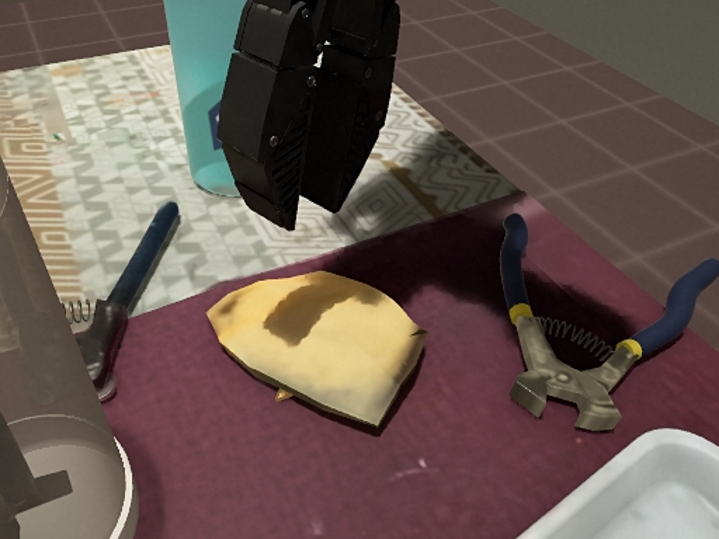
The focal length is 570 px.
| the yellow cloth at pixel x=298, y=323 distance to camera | 0.34 meters. |
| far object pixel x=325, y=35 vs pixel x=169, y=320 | Pixel x=169, y=320. |
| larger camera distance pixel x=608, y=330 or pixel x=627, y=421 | Pixel x=608, y=330. |
